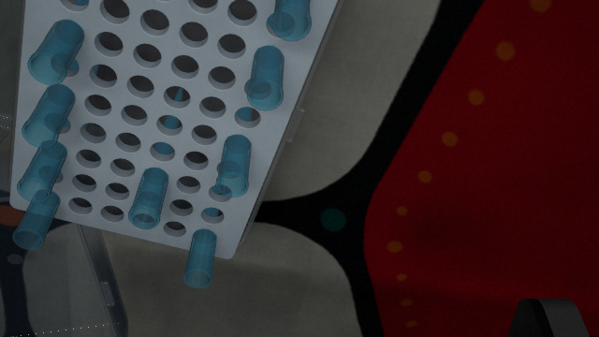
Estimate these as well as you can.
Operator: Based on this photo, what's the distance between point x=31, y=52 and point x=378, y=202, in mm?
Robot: 165 millimetres
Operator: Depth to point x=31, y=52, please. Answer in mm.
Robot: 176 millimetres
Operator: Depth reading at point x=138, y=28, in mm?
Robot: 171 millimetres
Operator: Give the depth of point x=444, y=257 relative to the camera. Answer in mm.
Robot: 313 millimetres
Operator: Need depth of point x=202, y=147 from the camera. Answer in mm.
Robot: 196 millimetres
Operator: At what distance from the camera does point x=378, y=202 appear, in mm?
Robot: 290 millimetres
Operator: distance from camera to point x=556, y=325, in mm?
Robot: 92 millimetres
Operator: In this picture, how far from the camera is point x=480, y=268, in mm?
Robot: 317 millimetres
